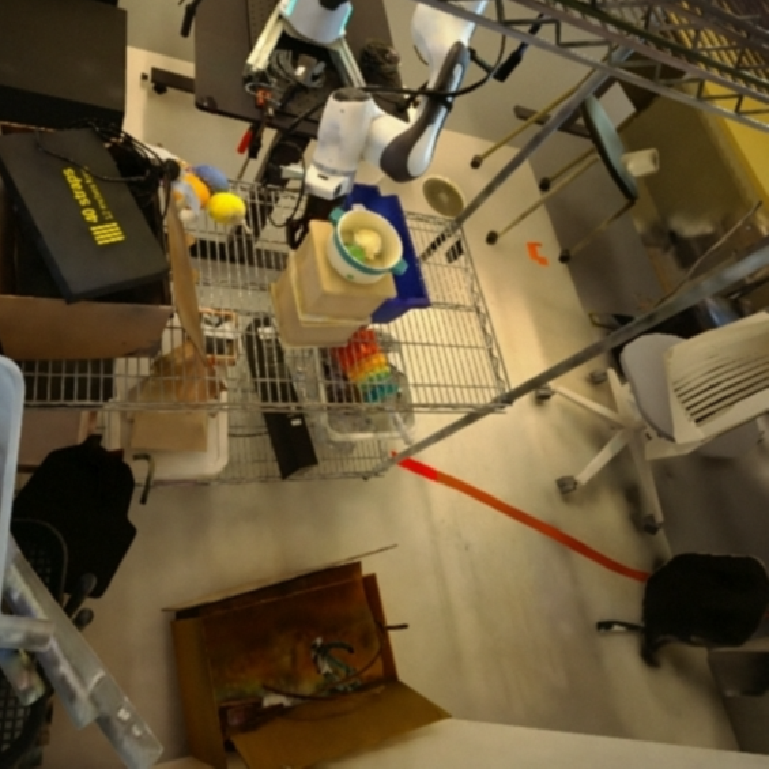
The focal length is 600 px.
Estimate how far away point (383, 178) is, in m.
2.677
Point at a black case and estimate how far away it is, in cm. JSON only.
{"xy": [113, 242], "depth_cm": 85.5}
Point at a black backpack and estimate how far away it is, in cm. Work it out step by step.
Pixel: (716, 588)
Opposite edges: (682, 552), (682, 645)
Apparent size = 645 - 552 = 93 px
True size ≈ 31.1 cm
Depth = focal length × true size / apparent size = 600 × 31.1 / 93 = 200.6 cm
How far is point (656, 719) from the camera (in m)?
2.020
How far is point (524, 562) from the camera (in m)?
2.078
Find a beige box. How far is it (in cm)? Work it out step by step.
Pixel: (330, 305)
Opposite edges: (291, 251), (369, 315)
Apparent size = √((369 - 291)² + (315 - 251)²) = 101 px
True size ≈ 19.7 cm
Depth = focal length × true size / apparent size = 600 × 19.7 / 101 = 117.0 cm
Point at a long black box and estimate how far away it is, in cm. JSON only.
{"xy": [286, 429], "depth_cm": 164.4}
